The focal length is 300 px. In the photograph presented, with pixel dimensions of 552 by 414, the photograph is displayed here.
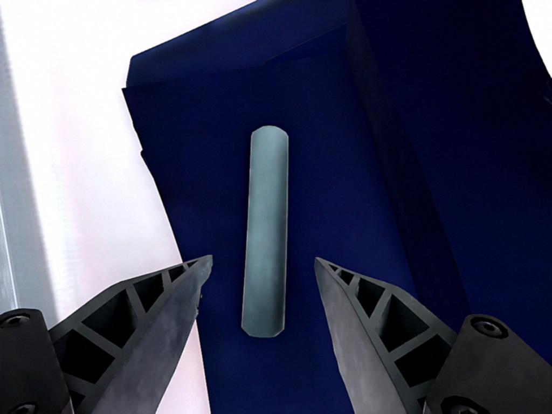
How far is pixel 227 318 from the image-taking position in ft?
0.437

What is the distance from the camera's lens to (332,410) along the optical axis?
13.3 centimetres

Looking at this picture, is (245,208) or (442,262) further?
(245,208)

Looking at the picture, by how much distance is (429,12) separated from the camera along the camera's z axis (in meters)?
0.105

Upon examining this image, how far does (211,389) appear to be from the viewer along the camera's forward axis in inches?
4.97

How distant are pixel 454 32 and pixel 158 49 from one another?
0.143 meters

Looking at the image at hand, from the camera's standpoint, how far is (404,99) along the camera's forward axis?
112 millimetres

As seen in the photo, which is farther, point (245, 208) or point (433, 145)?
point (245, 208)

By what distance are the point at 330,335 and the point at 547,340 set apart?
0.255 feet

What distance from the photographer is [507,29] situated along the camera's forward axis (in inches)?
3.58

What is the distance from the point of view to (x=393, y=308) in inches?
3.10

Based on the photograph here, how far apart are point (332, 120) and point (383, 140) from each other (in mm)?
36

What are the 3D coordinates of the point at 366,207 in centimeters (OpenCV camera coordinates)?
(4.6, 0.0, 15.6)

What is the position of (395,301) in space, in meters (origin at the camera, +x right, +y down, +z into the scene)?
(0.031, 0.024, 0.078)

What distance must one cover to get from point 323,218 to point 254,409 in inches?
3.50

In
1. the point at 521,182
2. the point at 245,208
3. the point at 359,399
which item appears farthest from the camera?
the point at 245,208

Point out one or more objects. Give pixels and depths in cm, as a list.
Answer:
- grey-green bar (273, 187): 13.2 cm

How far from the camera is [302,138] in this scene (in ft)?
0.519
